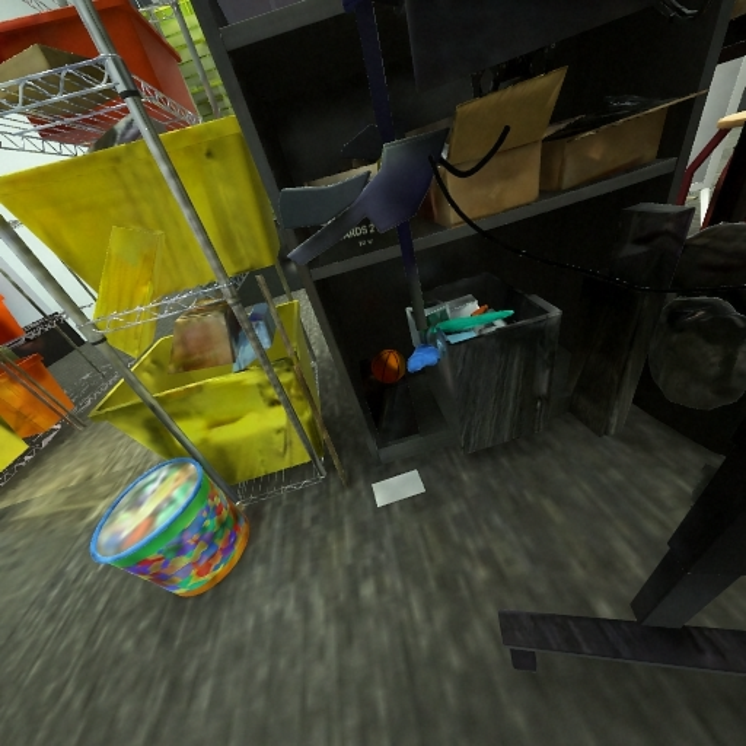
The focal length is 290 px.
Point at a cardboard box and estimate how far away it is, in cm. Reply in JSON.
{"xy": [644, 140], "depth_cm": 65.7}
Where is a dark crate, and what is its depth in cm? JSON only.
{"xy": [496, 375], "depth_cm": 77.2}
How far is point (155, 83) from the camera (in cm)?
70.2
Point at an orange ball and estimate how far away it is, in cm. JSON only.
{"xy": [385, 367], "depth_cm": 87.4}
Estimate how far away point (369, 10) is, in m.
0.220
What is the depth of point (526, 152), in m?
0.609
